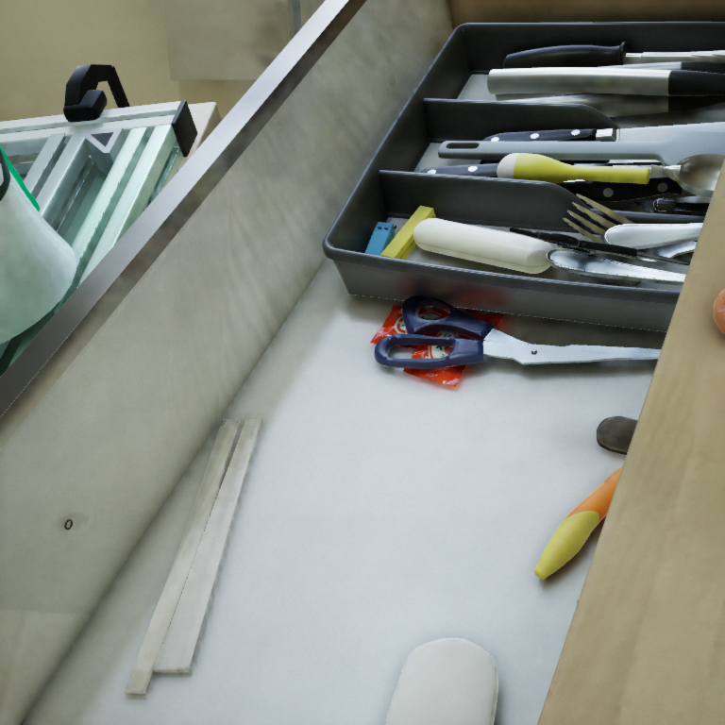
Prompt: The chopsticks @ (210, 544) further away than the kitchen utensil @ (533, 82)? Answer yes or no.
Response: No

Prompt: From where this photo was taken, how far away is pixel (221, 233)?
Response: About 26.9 in

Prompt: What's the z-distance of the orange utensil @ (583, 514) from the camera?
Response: About 23.1 in

